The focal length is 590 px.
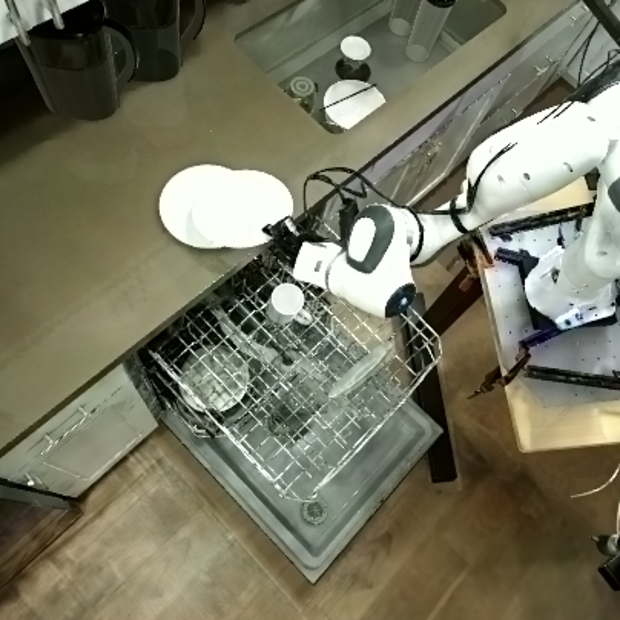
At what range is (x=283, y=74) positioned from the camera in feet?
5.60

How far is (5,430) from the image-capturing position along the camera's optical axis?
1080 millimetres

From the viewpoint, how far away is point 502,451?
6.953 feet

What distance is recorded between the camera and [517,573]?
6.512ft

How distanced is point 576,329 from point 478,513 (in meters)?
0.92

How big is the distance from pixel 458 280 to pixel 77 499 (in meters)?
1.33

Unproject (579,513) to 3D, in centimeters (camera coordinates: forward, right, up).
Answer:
(207.8, 94.9, -71.0)

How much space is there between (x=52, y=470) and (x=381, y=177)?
108.7cm

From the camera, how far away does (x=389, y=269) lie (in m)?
0.93

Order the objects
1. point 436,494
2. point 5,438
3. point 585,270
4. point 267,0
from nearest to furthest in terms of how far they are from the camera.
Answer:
point 5,438 < point 585,270 < point 267,0 < point 436,494

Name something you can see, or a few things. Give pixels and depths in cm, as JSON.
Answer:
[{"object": "white plate", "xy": [238, 194], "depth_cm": 122.8}, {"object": "dark clear pitcher", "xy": [69, 72], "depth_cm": 116.9}]

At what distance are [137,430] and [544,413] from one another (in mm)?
1094

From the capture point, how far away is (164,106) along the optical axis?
1355 millimetres

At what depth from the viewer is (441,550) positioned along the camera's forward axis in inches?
77.96

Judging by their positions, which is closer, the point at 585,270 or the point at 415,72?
the point at 585,270

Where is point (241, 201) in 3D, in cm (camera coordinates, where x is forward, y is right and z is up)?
(121.7, -13.8, 22.4)

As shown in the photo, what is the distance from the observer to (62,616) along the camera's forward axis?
1.79 m

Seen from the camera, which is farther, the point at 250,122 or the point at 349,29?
the point at 349,29
